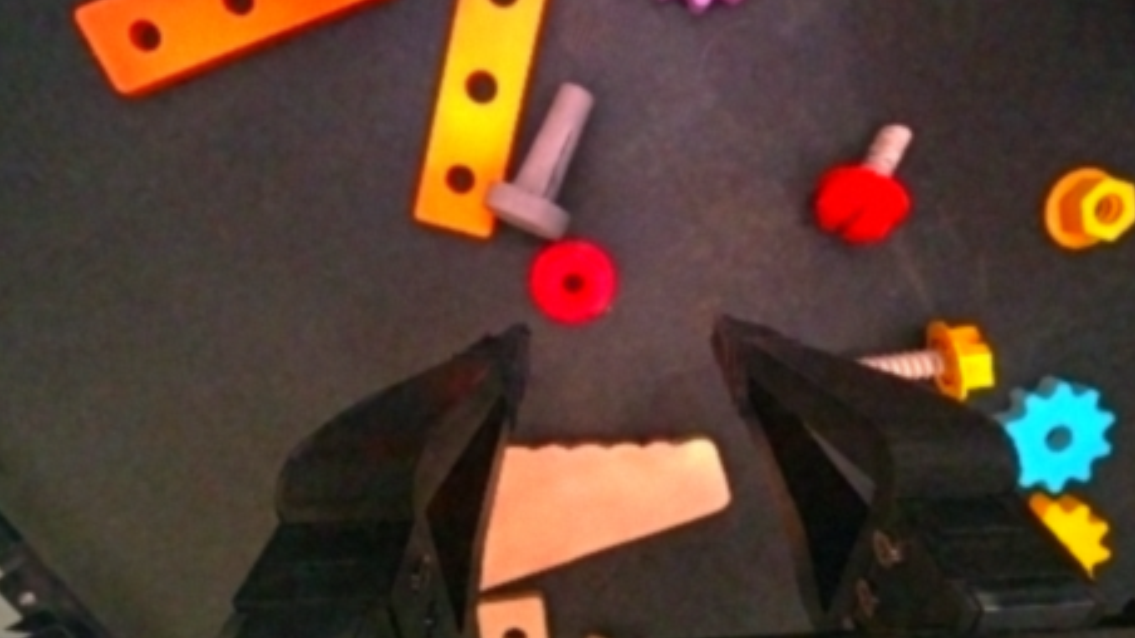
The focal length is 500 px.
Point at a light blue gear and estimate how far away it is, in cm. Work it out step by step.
Location: (1035, 405)
Edges: (1039, 384), (1077, 479)
Size in the image = sqrt((1077 - 1039)^2 + (479 - 384)^2) = 102 px
Physical size ≈ 4.8 cm
Depth = focal length * physical size / size in the image = 500 * 4.8 / 102 = 23.5 cm
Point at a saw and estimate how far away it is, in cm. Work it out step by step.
Location: (661, 475)
Edges: (572, 442), (607, 547)
Size in the image = sqrt((607 - 572)^2 + (547 - 442)^2) = 111 px
Physical size ≈ 5.2 cm
Depth = focal length * physical size / size in the image = 500 * 5.2 / 111 = 23.4 cm
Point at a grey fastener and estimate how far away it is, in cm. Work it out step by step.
Location: (553, 156)
Edges: (519, 225), (575, 85)
Size in the image = sqrt((575 - 519)^2 + (225 - 85)^2) = 151 px
Physical size ≈ 5.6 cm
Depth = focal length * physical size / size in the image = 500 * 5.6 / 151 = 18.5 cm
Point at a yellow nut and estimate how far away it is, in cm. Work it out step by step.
Location: (1075, 222)
Edges: (1091, 168), (1091, 243)
Size in the image = 243 - 168 = 75 px
Physical size ≈ 3.2 cm
Depth = focal length * physical size / size in the image = 500 * 3.2 / 75 = 21.3 cm
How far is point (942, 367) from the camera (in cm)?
20.5
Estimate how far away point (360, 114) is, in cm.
19.4
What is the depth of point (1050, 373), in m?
0.23
